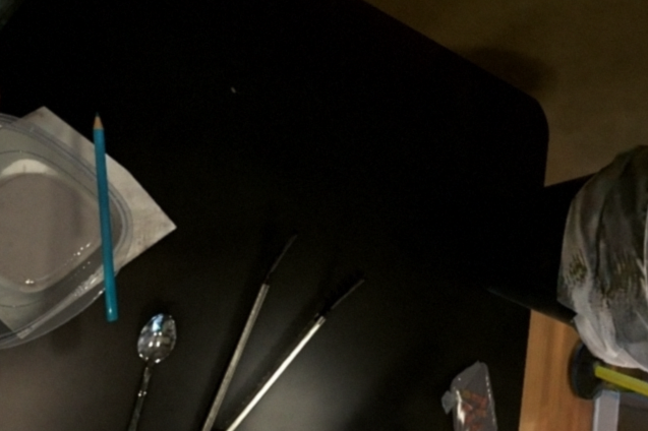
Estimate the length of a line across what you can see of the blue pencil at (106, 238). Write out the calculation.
Actual size ≈ 17.2 cm
Opposite edges: (97, 111), (112, 320)
Apparent size = √((112 - 97)² + (320 - 111)²) = 210 px
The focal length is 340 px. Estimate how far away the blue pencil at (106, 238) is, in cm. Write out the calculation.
Distance = focal length × actual size / apparent size = 340 × 17.2 / 210 = 27.8 cm
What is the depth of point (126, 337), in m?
0.369
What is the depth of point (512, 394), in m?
0.638
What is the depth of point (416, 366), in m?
0.541
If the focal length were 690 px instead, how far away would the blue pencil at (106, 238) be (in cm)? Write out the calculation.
Distance = focal length × actual size / apparent size = 690 × 17.2 / 210 = 56.5 cm
